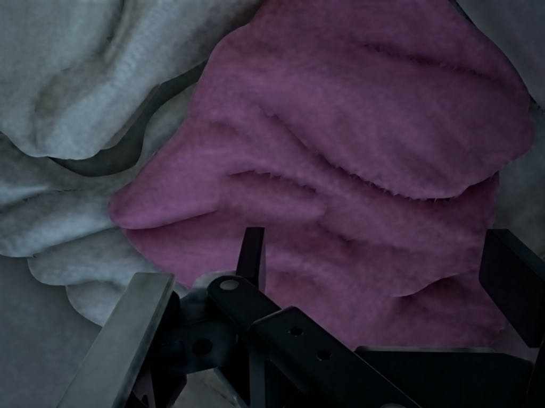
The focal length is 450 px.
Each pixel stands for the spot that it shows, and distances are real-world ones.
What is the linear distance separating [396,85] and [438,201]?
0.057 m

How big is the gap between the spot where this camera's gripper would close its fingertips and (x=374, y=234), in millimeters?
29

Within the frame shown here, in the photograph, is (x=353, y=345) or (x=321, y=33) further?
(x=353, y=345)

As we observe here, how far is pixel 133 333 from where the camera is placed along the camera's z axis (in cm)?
9.3

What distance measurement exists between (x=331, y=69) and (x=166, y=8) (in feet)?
0.212

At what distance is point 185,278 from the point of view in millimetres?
213

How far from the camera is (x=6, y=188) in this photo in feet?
0.710

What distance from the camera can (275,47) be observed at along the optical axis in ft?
0.551

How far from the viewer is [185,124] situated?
0.628 ft

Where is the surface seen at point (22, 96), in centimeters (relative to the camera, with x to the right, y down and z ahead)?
(-10.1, -4.4, 18.1)

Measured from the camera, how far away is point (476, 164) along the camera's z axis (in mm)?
190

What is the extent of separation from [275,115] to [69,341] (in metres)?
0.176

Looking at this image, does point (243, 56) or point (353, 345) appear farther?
point (353, 345)

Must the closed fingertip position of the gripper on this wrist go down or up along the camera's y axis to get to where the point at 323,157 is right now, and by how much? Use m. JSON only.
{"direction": "up", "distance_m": 0.034}

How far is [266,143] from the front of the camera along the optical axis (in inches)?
7.36

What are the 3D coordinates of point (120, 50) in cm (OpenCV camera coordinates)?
(-5.8, -5.8, 17.0)

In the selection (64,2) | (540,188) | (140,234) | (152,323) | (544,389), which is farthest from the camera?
(540,188)

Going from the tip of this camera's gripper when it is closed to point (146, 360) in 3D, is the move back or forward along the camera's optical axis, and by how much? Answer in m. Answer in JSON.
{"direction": "back", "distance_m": 0.078}

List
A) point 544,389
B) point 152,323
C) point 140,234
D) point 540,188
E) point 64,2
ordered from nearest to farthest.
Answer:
point 544,389 < point 152,323 < point 64,2 < point 140,234 < point 540,188

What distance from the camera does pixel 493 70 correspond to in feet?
0.642

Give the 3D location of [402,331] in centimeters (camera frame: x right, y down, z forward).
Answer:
(6.2, 6.2, 21.5)

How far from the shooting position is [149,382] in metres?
0.095

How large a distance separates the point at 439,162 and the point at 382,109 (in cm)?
3.4

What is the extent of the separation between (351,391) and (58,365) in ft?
0.700

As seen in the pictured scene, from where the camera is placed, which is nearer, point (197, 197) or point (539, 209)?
point (197, 197)

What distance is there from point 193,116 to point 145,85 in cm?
2.7

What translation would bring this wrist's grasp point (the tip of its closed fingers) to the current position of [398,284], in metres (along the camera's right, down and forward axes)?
(0.020, 0.022, 0.028)
